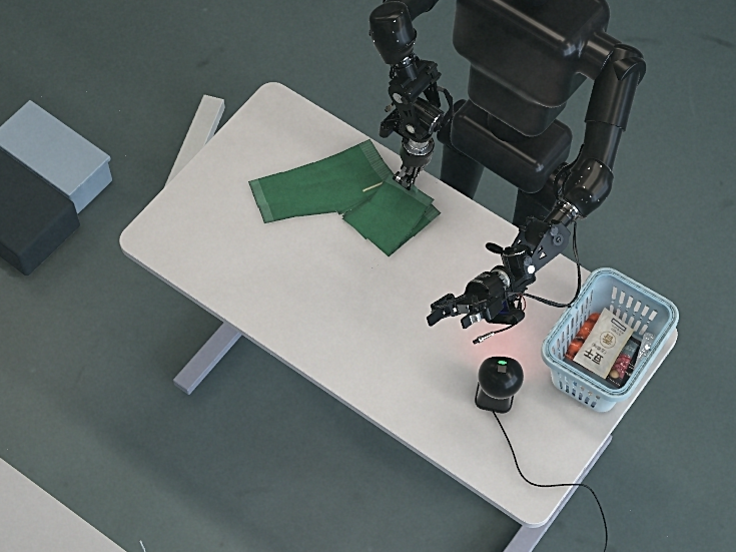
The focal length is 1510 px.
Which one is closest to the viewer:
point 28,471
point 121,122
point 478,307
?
point 478,307

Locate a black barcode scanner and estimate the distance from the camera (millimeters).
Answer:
[499, 373], 3228 millimeters

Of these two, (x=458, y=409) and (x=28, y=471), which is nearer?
(x=458, y=409)

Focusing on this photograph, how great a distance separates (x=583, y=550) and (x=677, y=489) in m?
0.32

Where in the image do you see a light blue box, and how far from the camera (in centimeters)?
(52, 139), 444.5 centimeters

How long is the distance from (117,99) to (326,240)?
4.566ft

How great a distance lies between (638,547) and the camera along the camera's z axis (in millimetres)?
3970

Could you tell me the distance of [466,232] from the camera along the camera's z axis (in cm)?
356.8

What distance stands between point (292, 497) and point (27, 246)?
1046mm

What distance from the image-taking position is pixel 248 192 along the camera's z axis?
142.55 inches

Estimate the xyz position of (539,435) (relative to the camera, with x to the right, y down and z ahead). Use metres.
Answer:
(0.375, 0.349, 3.313)

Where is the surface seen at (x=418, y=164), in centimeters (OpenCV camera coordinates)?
(11.4, -25.4, 345.2)

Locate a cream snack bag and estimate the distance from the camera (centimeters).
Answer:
(592, 354), 335.1 centimeters

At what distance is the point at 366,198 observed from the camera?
3.61 meters

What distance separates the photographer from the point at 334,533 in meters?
3.98

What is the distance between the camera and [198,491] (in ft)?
13.26

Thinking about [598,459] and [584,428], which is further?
[598,459]

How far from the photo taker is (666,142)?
181.29 inches

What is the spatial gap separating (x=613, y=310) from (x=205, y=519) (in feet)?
4.20

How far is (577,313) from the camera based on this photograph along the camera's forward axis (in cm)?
346.3

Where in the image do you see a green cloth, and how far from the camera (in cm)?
(339,191), 361.7 cm
